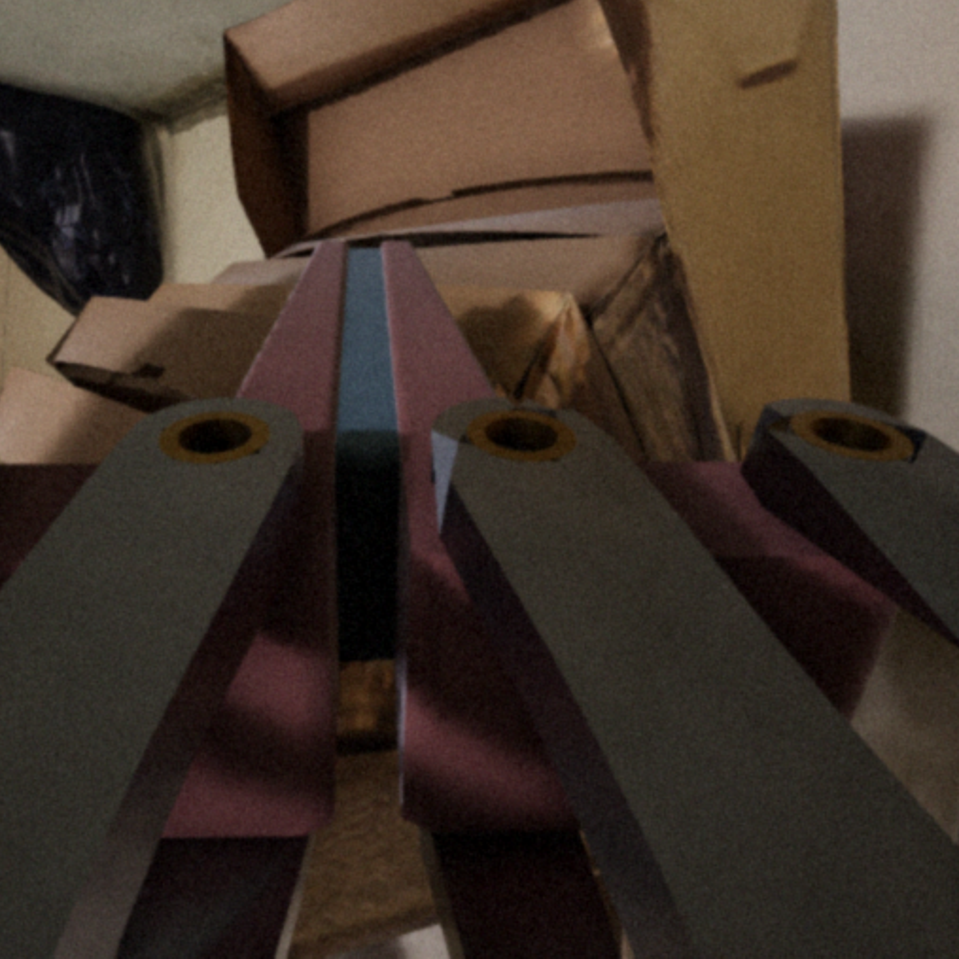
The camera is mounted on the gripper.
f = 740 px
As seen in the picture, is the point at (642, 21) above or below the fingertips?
Above.
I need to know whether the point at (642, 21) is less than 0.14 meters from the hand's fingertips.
Yes.
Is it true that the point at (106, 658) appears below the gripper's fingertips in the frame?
Yes.
